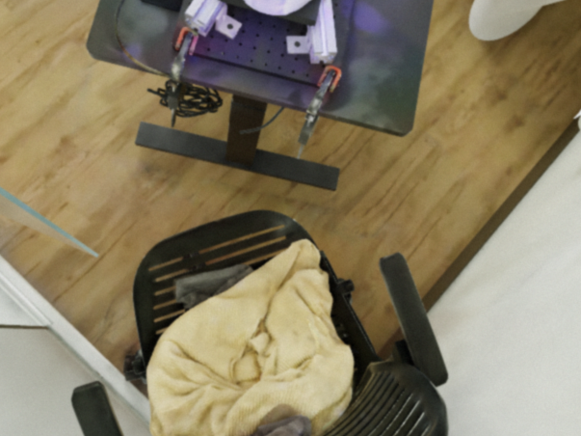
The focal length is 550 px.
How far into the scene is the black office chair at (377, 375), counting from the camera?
1.00 metres.
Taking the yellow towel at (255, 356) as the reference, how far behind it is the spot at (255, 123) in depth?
0.22 metres.
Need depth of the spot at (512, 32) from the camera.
1.94 metres.
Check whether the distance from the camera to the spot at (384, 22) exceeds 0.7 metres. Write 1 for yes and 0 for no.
1
